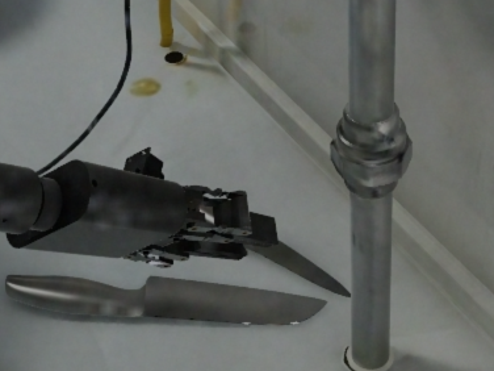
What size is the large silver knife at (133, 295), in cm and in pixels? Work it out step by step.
True size ≈ 29.5 cm
Edges: (5, 288), (323, 307)
Size in the image = √((323 − 5)² + (307 − 288)²) = 319 px
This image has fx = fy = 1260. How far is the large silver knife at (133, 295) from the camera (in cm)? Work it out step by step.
Depth = focal length × true size / size in the image = 1260 × 29.5 / 319 = 116.5 cm
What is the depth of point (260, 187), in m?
1.283
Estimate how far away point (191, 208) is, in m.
0.952
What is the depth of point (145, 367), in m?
1.116
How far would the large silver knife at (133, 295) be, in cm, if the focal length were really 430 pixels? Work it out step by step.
Depth = focal length × true size / size in the image = 430 × 29.5 / 319 = 39.8 cm
